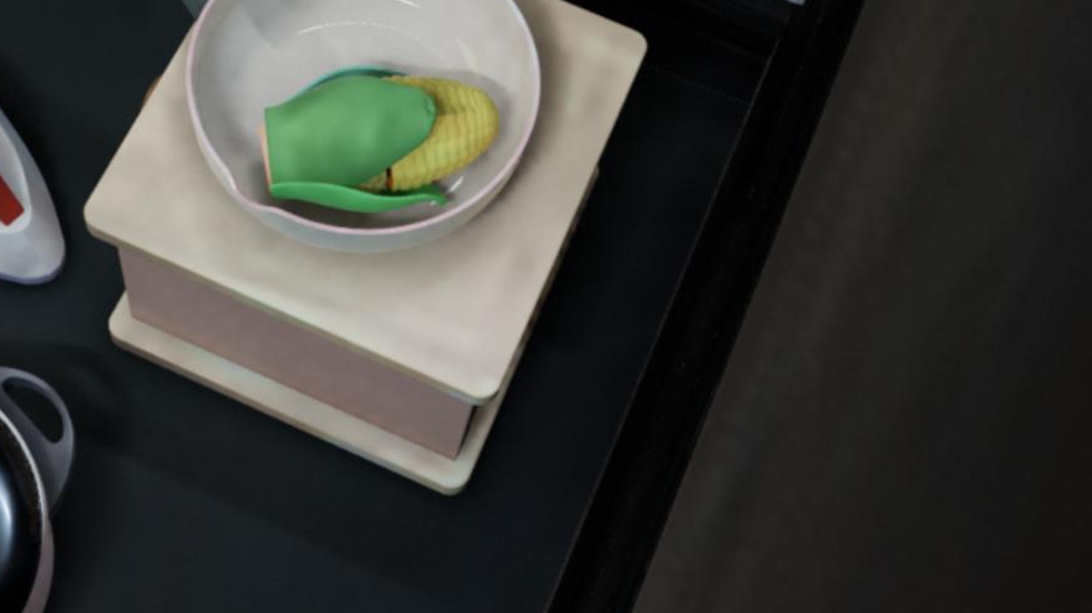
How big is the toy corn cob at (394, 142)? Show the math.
Real span ≈ 7.1 cm
Edges: (260, 123), (479, 155)
Span in the image = √((479 − 260)² + (155 − 123)²) = 221 px
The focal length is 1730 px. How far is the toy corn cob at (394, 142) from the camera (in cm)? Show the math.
Depth = focal length × real span ÷ span in the image = 1730 × 7.1 ÷ 221 = 55.6 cm
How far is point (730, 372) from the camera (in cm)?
61.0
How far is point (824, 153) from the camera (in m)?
0.615
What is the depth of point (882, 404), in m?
0.320
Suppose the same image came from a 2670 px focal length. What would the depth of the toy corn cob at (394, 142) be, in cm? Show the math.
Depth = focal length × real span ÷ span in the image = 2670 × 7.1 ÷ 221 = 85.8 cm
